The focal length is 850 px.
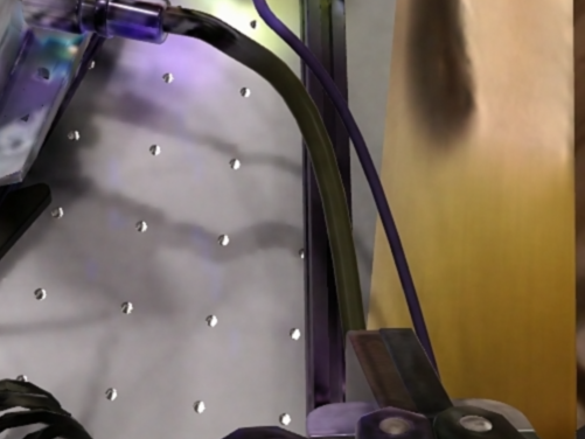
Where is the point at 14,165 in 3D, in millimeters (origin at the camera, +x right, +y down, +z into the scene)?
(-119, -23, 359)

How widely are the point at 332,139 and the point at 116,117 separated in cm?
10.8

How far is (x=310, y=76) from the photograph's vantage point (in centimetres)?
42.3

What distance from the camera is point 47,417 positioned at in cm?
33.9

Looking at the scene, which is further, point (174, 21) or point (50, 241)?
point (50, 241)

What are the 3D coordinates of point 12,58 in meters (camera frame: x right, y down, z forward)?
(-0.122, -0.070, 0.365)

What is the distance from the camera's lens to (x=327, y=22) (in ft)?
1.448

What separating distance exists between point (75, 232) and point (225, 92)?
105 mm

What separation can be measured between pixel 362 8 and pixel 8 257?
0.748ft

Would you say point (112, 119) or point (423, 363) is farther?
point (112, 119)

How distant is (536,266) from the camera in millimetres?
452

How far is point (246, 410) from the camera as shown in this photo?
15.29 inches

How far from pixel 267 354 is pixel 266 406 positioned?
0.024m

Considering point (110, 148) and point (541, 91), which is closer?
point (110, 148)

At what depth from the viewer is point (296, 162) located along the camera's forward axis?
0.430 meters

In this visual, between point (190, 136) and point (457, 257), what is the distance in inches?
5.95

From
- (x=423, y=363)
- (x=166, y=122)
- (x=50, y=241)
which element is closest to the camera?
(x=423, y=363)

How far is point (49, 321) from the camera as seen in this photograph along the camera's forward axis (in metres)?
0.383

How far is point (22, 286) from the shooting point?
0.386 metres

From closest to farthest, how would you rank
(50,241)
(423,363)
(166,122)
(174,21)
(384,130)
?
(423,363), (174,21), (50,241), (166,122), (384,130)

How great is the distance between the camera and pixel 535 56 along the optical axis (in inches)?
19.35

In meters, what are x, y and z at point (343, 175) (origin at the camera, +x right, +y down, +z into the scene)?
(0.025, -0.021, 0.411)

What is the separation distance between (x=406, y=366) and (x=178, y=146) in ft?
0.938
